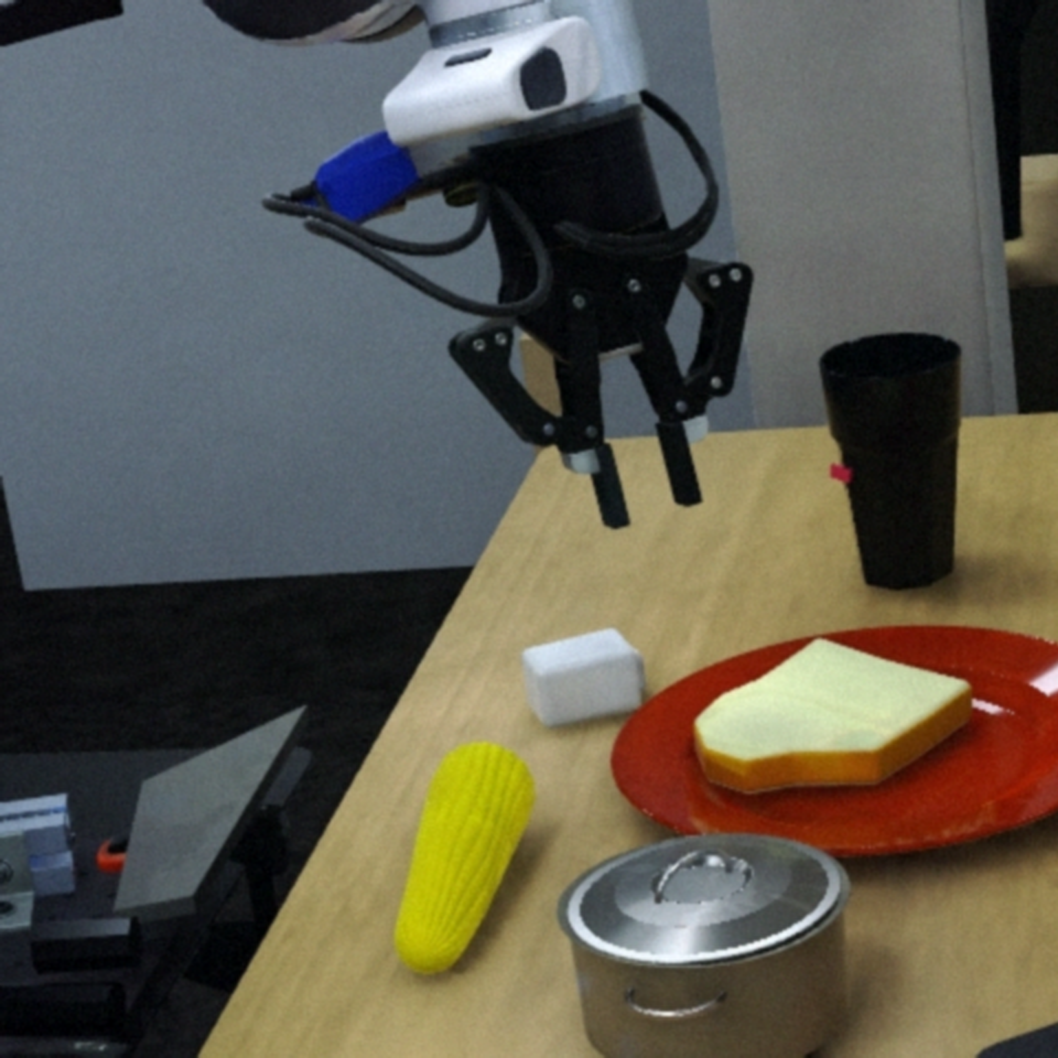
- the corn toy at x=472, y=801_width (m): 0.04
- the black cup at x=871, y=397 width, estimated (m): 0.06
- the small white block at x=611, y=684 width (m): 0.06
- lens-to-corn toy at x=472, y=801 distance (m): 1.40
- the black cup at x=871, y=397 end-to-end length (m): 0.14
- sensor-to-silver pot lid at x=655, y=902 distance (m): 1.24
